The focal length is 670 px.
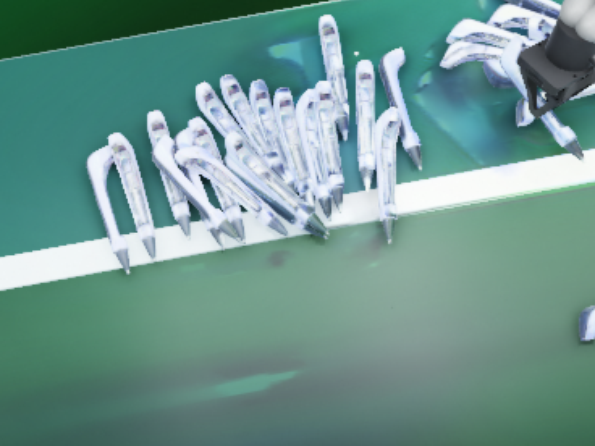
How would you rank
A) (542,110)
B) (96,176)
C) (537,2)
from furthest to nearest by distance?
(537,2) > (96,176) > (542,110)

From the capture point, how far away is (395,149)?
0.90 meters

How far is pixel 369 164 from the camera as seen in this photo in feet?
2.92

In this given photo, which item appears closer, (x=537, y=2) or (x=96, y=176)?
(x=96, y=176)

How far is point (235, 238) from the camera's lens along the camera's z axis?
0.85m

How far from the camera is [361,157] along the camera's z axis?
35.25 inches

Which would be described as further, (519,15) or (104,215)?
(519,15)

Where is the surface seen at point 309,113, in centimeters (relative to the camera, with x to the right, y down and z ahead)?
(1.6, -15.1, 92.7)

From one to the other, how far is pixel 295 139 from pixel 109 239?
281mm

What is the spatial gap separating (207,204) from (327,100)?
0.23m

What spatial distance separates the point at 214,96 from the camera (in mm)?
934

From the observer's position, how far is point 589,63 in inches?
29.62

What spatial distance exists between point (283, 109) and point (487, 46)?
0.972ft

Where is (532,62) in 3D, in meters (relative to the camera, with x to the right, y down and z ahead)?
(0.267, -0.184, 0.766)

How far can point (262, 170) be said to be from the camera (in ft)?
2.88

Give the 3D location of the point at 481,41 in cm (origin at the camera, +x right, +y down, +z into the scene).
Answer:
(26.2, -26.1, 96.4)

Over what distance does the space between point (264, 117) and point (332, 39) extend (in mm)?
156

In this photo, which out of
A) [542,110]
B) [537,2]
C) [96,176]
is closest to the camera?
[542,110]

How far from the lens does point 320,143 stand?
90.8cm

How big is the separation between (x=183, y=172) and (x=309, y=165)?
0.557 feet

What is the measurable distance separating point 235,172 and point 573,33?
1.424 ft

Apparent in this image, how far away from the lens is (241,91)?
3.039ft
